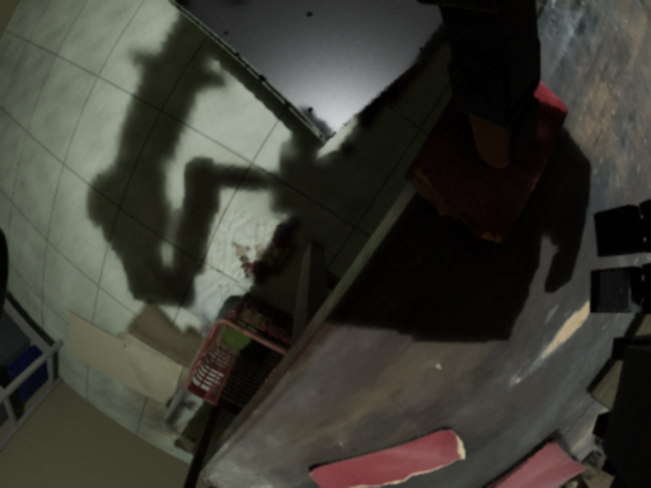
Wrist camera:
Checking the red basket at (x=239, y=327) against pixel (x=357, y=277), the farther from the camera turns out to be the red basket at (x=239, y=327).
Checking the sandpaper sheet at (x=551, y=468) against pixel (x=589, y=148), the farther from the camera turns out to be the sandpaper sheet at (x=551, y=468).
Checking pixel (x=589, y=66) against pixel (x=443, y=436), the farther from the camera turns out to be pixel (x=443, y=436).
